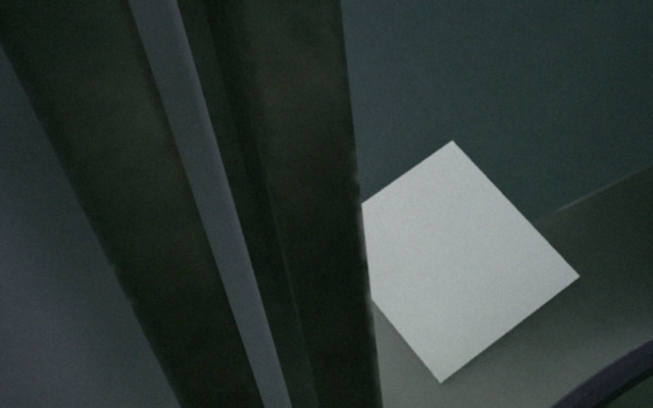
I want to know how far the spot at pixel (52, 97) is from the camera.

10.2 centimeters

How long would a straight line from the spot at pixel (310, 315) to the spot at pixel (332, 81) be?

4.7 centimeters

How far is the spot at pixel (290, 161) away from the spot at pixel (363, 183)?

16.1 centimeters

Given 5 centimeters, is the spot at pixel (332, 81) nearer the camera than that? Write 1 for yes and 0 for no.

0

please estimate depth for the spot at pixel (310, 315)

15.7 centimeters

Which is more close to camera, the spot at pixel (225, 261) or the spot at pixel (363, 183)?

the spot at pixel (225, 261)

